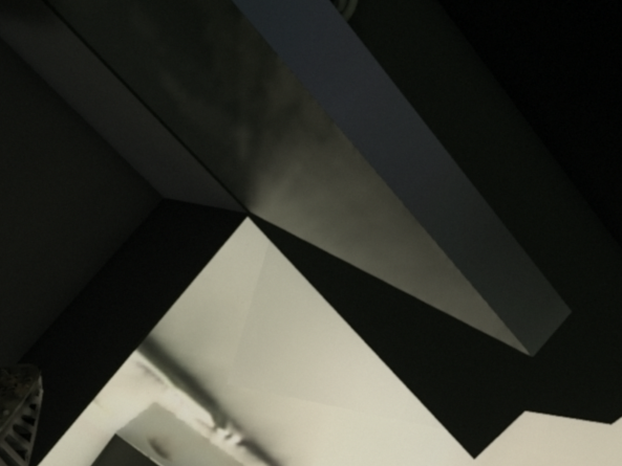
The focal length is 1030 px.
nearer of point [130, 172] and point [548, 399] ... point [130, 172]
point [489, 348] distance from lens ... 762 mm
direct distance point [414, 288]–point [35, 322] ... 294 mm
